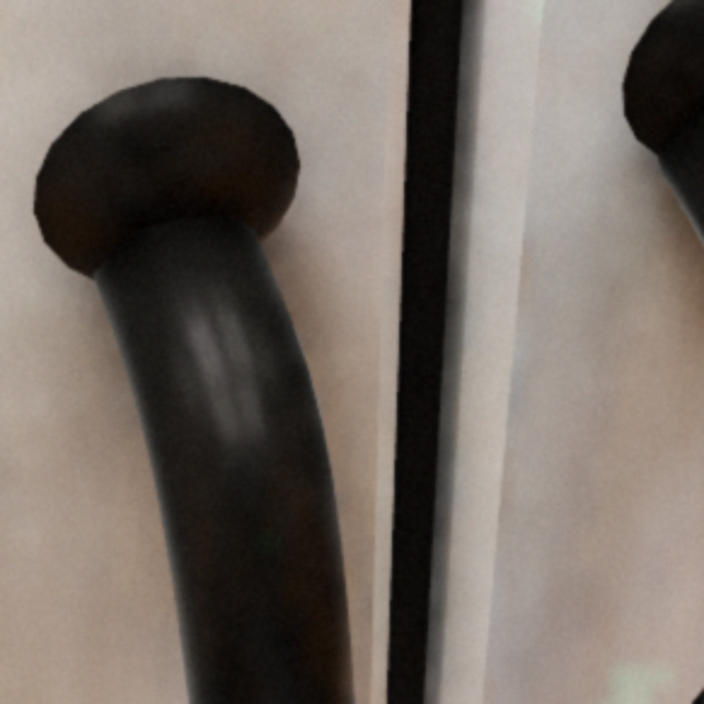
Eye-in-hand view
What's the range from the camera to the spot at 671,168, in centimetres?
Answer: 11.3 cm
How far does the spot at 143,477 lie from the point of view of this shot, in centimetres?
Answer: 11.7 cm
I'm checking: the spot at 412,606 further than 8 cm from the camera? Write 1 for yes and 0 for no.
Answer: 1
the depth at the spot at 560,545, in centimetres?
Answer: 13.5 cm
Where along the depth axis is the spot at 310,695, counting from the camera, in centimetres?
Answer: 10.1 cm
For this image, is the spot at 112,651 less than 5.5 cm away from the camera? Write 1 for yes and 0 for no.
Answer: 0
